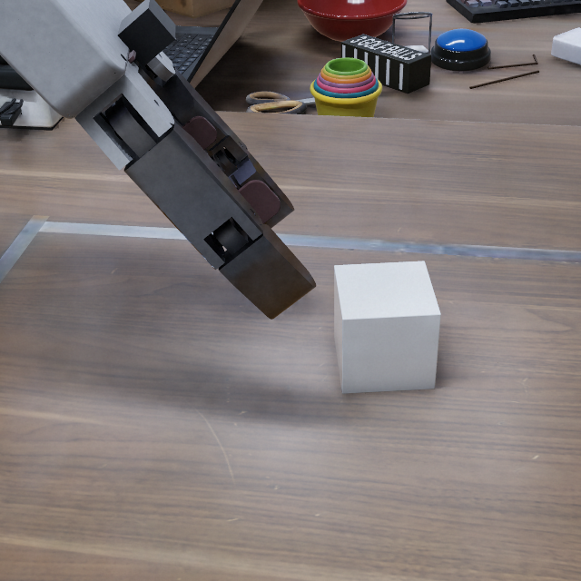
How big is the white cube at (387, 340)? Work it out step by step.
True size ≈ 9.1 cm
Edges: (384, 263), (390, 391)
Size in pixels = √((390 − 384)² + (391 − 263)²) = 128 px
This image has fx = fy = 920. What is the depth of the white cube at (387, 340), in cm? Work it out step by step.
Depth = focal length × true size / size in pixels = 920 × 9.1 / 128 = 65.4 cm
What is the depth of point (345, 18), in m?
1.308
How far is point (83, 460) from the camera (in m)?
0.599
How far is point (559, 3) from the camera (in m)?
1.446
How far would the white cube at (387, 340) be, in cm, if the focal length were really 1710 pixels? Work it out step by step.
Depth = focal length × true size / size in pixels = 1710 × 9.1 / 128 = 121.6 cm
